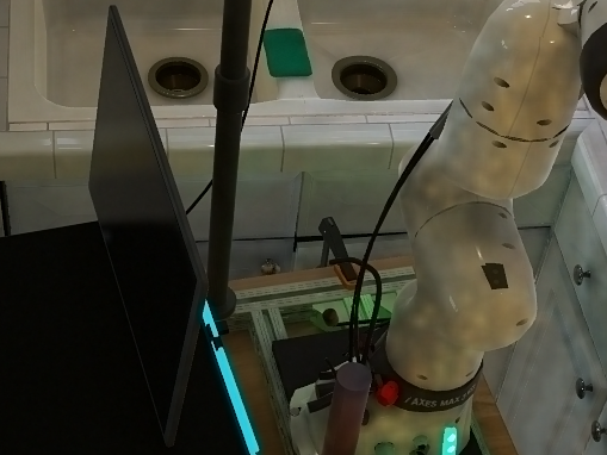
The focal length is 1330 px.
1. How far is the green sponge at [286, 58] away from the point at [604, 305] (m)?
~0.59 m.
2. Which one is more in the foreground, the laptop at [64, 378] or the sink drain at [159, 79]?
The laptop.
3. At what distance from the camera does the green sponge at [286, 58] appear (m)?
~1.99 m.
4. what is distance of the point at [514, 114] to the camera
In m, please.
~1.17 m.
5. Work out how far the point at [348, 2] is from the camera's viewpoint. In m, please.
~2.32 m.
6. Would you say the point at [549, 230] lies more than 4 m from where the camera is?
No.
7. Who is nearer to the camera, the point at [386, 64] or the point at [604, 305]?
The point at [604, 305].
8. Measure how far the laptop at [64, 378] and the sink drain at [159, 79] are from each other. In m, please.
~0.97 m.
